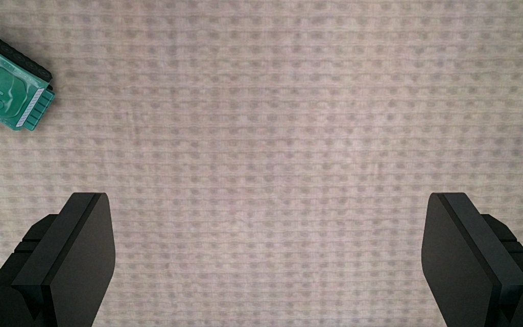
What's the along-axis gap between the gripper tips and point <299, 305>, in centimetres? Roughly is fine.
19
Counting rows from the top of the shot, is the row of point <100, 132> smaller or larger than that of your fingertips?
smaller
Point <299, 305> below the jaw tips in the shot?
yep
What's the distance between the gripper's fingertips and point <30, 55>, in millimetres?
229
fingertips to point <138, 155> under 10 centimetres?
nope
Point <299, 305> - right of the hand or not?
yep
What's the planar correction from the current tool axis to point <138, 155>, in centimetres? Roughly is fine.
left 8; down 7
